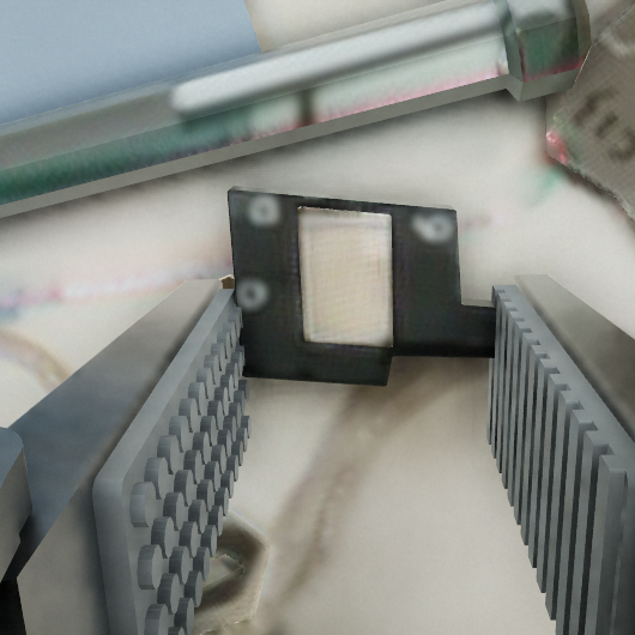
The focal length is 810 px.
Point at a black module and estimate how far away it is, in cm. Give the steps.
Position in the image: (320, 303)
Edge pixels: (234, 281), (461, 296)
Apparent size = sqrt((461 - 234)^2 + (296 - 281)^2) = 227 px
Actual size: about 2.9 cm
Distance from the camera = focal length * actual size / apparent size = 810 * 2.9 / 227 = 10.3 cm
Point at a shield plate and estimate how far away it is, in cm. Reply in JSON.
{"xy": [633, 138], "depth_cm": 11.0}
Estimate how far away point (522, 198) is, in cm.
11.5
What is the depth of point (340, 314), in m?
0.10
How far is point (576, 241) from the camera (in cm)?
11.7
